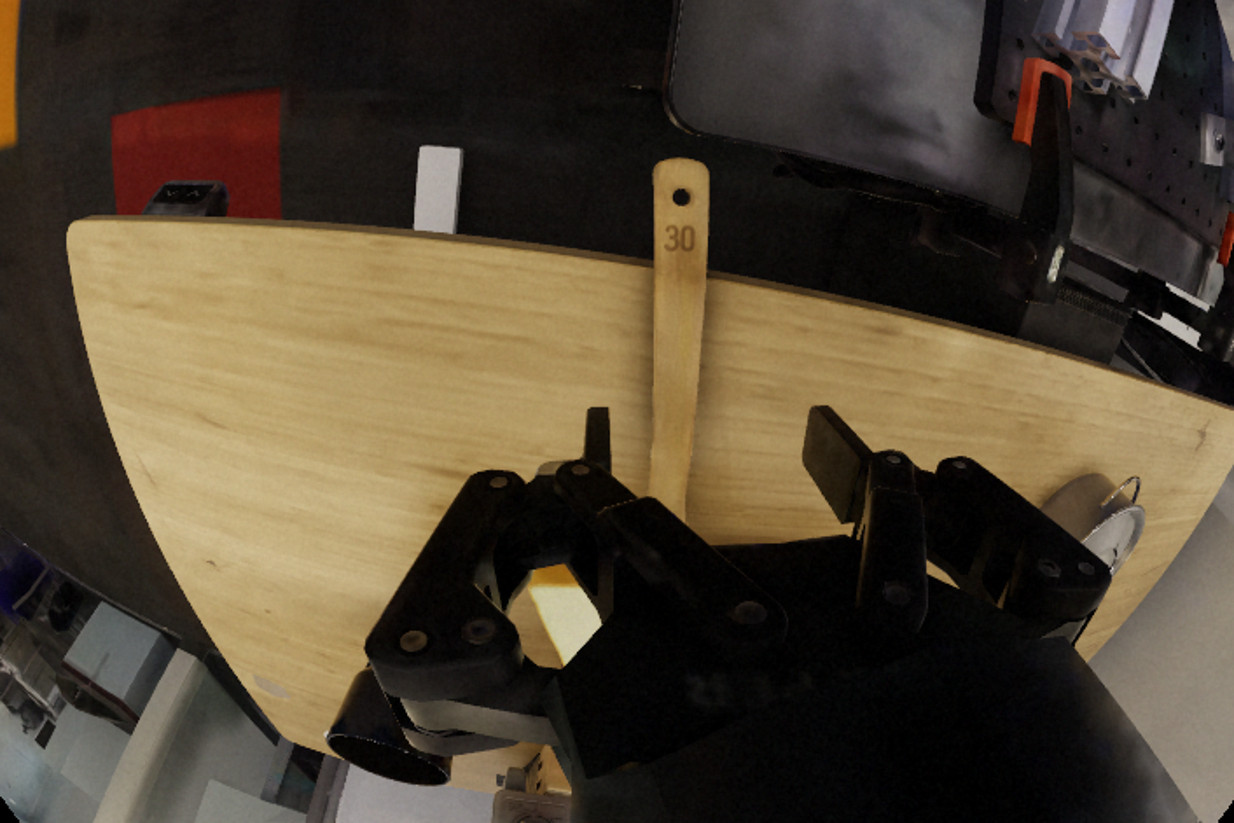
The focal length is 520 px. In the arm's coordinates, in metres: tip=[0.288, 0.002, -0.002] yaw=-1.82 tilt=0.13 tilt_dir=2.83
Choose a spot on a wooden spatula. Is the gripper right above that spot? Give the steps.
Wooden spatula: pixel (675, 383)
Spot straight below the gripper: (685, 346)
Gap right in the image ≈ -0.004 m
Gap up in the image ≈ -0.017 m
Image right, in the arm's axes = (cos(yaw), sin(yaw)) = (cos(-1.82), sin(-1.82)) = (-0.247, -0.969)
Image up, in the arm's axes = (-sin(yaw), cos(yaw)) = (0.969, -0.247)
Move = gap right × image right + gap up × image up = -0.004 × (-0.247, -0.969) + (-0.017) × (0.969, -0.247) = (-0.015, 0.008) m
Goal = tip + move = (0.288, 0.002) + (-0.015, 0.008) = (0.273, 0.010) m
Distance to move = √((-0.015)² + 0.008²) = 0.017 m
Lined up (within 0.02 m)? 0.017 < 0.02, so yes
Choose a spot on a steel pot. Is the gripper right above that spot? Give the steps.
Steel pot: pixel (1077, 498)
Spot straight below the gripper: (685, 346)
Gap right in the image ≈ 0.319 m
Gap up in the image ≈ -0.115 m
Image right, in the arm's axes = (cos(yaw), sin(yaw)) = (cos(-1.82), sin(-1.82)) = (-0.247, -0.969)
Image up, in the arm's axes = (-sin(yaw), cos(yaw)) = (0.969, -0.247)
Move = gap right × image right + gap up × image up = 0.319 × (-0.247, -0.969) + (-0.115) × (0.969, -0.247) = (-0.190, -0.281) m
Goal = tip + move = (0.288, 0.002) + (-0.190, -0.281) = (0.098, -0.279) m
Distance to move = √((-0.190)² + (-0.281)²) = 0.339 m
Lined up (within 0.02 m)? 0.339 ≥ 0.02, so no
